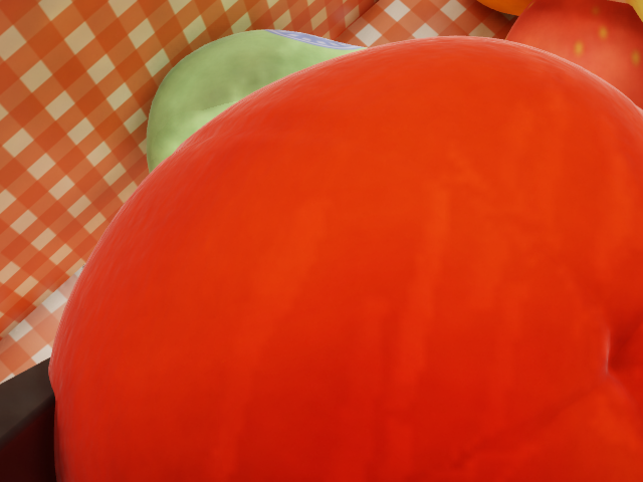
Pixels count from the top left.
In camera coordinates, the spot at pixel (390, 118) has a depth of 3.0 inches.
From the viewpoint of this photo, the spot at pixel (366, 410) is 2.5 inches away.
The spot at pixel (426, 386) lies at roughly 2.5 inches from the camera.
Checking the spot at pixel (203, 73) against the spot at pixel (446, 232), the one with less depth is the spot at pixel (446, 232).
The spot at pixel (337, 327) has a depth from the camera of 2.6 inches.
The actual distance between the spot at pixel (366, 410) and the spot at pixel (203, 73) is close to 4.7 inches.
